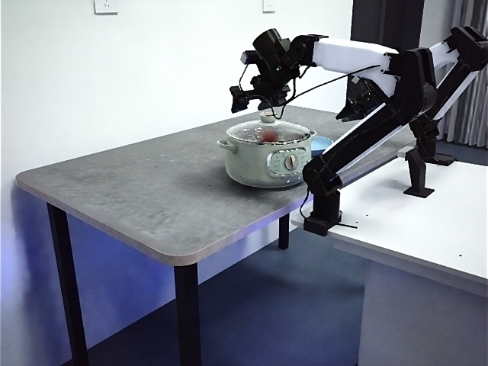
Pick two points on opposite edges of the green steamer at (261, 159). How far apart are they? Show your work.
True span ≈ 23.8 cm
Edge pixels: (225, 161), (311, 158)
Span in the image = sqrt((311 - 225)^2 + (161 - 158)^2) = 86 px
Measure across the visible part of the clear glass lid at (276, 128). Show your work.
True span ≈ 22.4 cm
Edge pixels: (228, 128), (307, 128)
Span in the image = 307 - 228 = 79 px
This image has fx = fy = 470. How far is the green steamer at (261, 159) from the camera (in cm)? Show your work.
Distance = focal length * true span / span in the image = 470 * 23.8 / 86 = 130.1 cm
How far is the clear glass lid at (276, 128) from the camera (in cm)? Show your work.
Distance = focal length * true span / span in the image = 470 * 22.4 / 79 = 133.3 cm
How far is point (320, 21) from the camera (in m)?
2.476
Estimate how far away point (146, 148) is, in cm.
167.9
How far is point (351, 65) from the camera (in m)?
0.926
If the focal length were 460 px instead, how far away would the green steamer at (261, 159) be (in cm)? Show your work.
Distance = focal length * true span / span in the image = 460 * 23.8 / 86 = 127.3 cm
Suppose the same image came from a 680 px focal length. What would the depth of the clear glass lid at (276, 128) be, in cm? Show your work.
Distance = focal length * true span / span in the image = 680 * 22.4 / 79 = 192.8 cm
